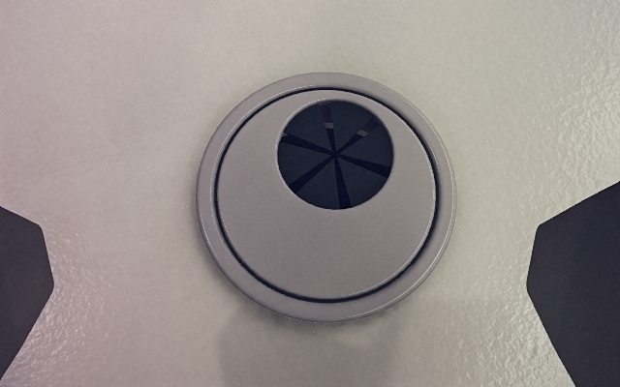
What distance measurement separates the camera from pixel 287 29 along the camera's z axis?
0.17m

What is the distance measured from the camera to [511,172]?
15.6 centimetres

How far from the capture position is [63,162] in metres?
0.16

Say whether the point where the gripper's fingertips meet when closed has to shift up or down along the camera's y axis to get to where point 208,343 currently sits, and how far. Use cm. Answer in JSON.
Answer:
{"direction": "down", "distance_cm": 2.4}

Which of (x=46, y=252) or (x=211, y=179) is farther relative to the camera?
(x=211, y=179)

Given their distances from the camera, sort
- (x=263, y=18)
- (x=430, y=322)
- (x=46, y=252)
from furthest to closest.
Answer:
(x=263, y=18)
(x=430, y=322)
(x=46, y=252)

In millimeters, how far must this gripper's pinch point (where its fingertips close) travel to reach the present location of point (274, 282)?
45

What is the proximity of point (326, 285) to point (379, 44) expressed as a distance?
0.204ft

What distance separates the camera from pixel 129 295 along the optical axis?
148 millimetres

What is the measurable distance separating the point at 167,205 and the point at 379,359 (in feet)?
0.19

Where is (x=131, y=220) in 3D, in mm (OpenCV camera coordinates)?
(-41, 6, 153)

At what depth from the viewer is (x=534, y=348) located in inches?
5.69

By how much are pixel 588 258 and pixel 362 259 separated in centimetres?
7.0

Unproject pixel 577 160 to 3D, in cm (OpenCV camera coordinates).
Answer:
(6.3, -0.8, 15.7)

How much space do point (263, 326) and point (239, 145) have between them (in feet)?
0.14

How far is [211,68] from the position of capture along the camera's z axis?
164 millimetres

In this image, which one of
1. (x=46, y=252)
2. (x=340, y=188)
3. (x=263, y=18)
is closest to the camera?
(x=46, y=252)

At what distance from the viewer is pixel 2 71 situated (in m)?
0.16

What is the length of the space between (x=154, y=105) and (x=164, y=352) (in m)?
0.06

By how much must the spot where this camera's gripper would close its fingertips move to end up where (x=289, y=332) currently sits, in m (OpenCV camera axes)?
(-0.001, 0.021, 0.044)

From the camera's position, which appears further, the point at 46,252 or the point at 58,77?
the point at 58,77

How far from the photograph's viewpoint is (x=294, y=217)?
0.491 feet

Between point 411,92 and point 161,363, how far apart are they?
0.09 metres

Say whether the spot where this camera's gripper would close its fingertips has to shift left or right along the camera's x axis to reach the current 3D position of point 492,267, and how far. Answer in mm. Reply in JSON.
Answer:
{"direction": "right", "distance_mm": 44}

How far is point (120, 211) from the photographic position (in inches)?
6.04

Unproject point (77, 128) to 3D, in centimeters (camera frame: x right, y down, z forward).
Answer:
(-5.6, -1.6, 15.9)
